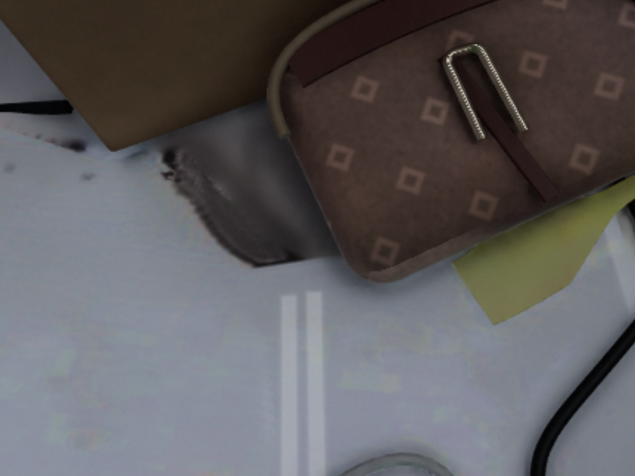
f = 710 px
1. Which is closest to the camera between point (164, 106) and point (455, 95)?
Point (455, 95)
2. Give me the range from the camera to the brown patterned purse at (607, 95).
12.4in
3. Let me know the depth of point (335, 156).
12.9in
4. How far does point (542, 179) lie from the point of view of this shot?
12.3in
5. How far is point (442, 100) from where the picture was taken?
12.8in
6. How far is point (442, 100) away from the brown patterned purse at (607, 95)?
2.8in
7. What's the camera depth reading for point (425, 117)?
12.8in
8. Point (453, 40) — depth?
12.9in
